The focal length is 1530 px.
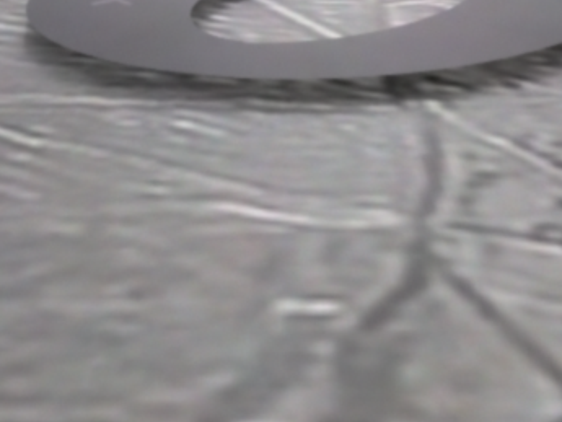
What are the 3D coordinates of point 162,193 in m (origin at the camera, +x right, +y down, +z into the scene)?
(-0.015, -0.002, 0.191)

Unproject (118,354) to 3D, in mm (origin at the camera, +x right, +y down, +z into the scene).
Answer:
(-16, 14, 149)

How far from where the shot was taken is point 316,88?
23.4 centimetres

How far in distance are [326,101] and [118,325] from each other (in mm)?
81

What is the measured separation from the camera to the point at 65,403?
0.140 meters

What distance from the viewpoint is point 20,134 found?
21.2 centimetres

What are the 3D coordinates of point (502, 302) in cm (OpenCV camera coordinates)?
(2.3, 1.0, 16.1)

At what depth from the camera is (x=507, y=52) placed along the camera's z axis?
0.782 ft

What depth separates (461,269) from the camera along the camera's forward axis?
0.169 metres

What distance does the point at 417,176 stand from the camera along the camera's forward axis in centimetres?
19.7

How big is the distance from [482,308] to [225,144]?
0.061m

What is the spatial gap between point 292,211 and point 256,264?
0.017 metres

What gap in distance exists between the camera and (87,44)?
0.240 meters

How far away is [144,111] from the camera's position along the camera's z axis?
222 mm

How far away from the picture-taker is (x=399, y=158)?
0.669 feet
